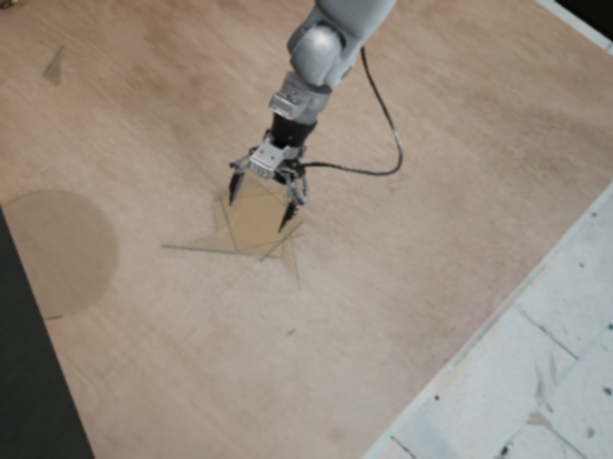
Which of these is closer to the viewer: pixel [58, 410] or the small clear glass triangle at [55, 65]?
pixel [58, 410]
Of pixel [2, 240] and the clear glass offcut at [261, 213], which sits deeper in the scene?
clear glass offcut at [261, 213]
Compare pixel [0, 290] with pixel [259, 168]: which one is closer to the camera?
pixel [0, 290]
